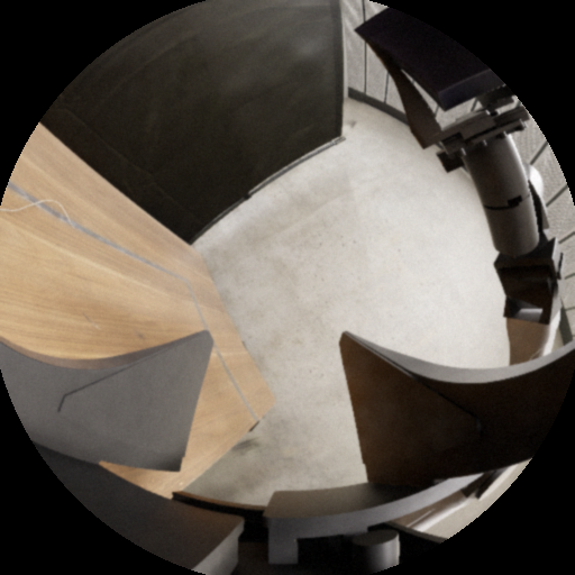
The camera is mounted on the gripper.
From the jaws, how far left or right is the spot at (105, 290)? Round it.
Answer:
left: 32cm
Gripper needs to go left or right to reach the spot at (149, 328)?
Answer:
left
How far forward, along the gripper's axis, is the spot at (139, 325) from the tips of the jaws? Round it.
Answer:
roughly 12cm
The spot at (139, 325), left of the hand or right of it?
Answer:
left
